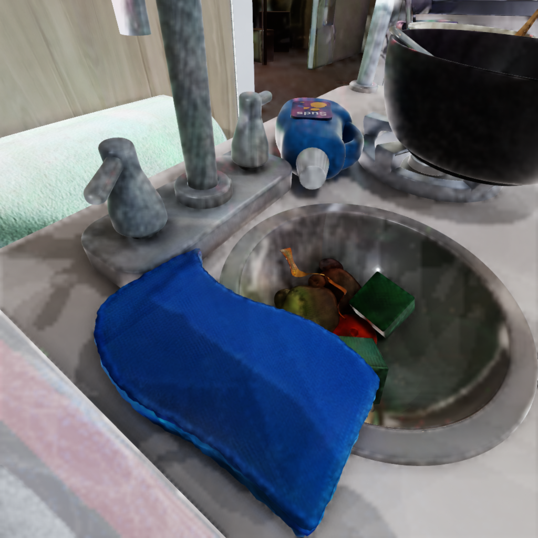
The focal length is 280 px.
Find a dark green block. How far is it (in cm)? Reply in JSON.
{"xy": [384, 306], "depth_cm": 18.6}
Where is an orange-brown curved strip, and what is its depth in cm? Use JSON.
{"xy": [292, 266], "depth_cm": 19.5}
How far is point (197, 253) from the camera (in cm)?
15.1
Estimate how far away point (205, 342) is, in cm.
11.1
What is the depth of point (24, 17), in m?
0.433
